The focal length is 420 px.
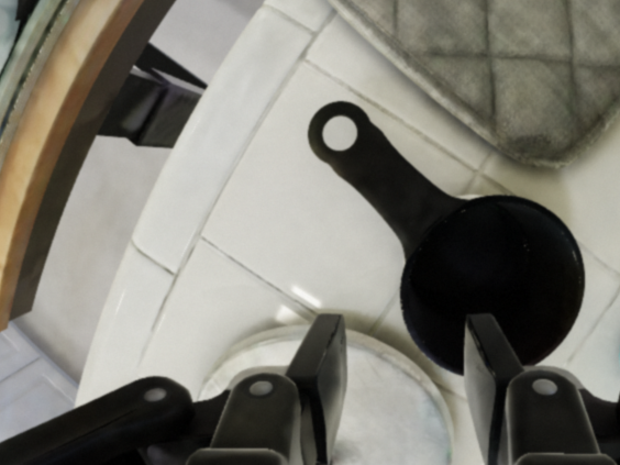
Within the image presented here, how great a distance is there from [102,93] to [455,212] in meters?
0.408

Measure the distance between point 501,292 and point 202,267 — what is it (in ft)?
0.549

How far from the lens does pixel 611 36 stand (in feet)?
0.541

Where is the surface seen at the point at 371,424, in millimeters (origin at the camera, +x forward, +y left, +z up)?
(206, -29, -102)

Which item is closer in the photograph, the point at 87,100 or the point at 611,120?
the point at 611,120

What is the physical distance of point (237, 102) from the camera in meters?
0.219

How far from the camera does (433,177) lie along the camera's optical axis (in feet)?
0.679

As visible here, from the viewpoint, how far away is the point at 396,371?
202 mm

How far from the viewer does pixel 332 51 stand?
0.679 ft

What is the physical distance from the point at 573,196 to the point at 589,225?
0.067 feet

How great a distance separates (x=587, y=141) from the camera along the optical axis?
0.589 ft

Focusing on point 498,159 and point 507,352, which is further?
point 498,159

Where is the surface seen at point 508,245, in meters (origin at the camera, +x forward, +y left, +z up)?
(0.202, -0.103, -0.007)

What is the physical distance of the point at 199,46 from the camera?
114.8cm

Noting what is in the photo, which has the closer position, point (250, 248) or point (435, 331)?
point (435, 331)

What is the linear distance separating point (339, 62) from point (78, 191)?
1.357 metres

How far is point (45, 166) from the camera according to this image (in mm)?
382
